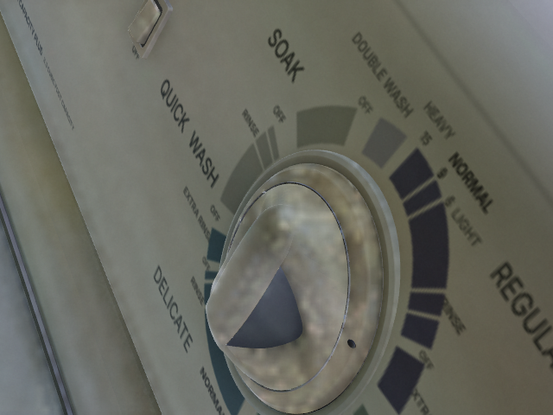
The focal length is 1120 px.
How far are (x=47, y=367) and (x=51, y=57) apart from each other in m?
0.122

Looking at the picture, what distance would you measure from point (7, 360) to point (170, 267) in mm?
86

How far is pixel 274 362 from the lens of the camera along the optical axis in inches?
11.08

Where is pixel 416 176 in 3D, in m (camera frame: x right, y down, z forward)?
(0.033, -0.007, 0.265)

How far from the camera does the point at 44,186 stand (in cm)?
44.4

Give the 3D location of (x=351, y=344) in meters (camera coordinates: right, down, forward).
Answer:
(0.018, 0.033, 0.265)

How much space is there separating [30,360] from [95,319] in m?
0.027

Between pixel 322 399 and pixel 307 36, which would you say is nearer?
pixel 322 399

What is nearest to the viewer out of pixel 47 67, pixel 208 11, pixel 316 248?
pixel 316 248

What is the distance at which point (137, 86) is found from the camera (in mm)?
369

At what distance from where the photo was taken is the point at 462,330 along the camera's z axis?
0.246 metres

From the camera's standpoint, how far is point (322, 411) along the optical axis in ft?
0.904

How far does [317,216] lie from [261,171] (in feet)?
0.143

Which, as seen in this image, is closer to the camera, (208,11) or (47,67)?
(208,11)

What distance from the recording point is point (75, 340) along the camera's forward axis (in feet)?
1.301

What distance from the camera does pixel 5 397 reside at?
15.04 inches

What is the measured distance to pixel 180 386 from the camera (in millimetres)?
341
